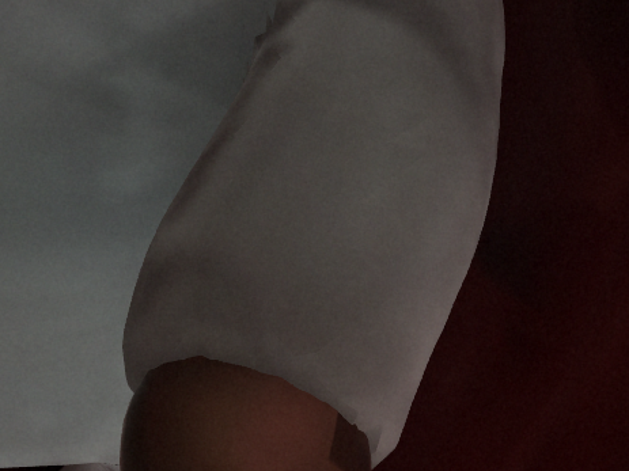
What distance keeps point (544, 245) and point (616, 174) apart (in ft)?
0.130

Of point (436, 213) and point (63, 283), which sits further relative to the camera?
point (63, 283)

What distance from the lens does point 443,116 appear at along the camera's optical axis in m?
0.134

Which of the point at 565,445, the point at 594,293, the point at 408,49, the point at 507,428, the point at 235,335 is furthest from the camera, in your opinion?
the point at 507,428

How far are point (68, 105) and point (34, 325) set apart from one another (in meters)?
0.059

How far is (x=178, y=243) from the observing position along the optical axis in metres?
0.121

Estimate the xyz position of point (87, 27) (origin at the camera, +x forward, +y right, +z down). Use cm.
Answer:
(14.9, -3.9, -3.6)

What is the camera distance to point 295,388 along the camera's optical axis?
110 millimetres

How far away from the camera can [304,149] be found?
0.125 m

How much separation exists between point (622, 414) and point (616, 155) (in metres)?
0.086

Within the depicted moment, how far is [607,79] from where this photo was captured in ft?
0.798

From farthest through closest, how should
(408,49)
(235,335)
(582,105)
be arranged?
(582,105)
(408,49)
(235,335)

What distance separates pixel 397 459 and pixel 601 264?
152 millimetres

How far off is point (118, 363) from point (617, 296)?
156 mm

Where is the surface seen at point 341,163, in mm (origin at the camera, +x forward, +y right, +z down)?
(124, 4, -10)

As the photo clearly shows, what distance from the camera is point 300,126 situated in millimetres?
127

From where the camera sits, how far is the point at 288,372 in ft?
0.362

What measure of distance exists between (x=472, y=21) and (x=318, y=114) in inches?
1.60

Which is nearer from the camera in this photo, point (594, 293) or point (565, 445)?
point (594, 293)

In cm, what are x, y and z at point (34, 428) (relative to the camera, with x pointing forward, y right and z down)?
(21.7, -7.1, 4.9)

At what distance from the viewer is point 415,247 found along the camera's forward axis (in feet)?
0.406

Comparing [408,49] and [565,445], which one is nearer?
[408,49]

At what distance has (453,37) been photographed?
0.145 metres
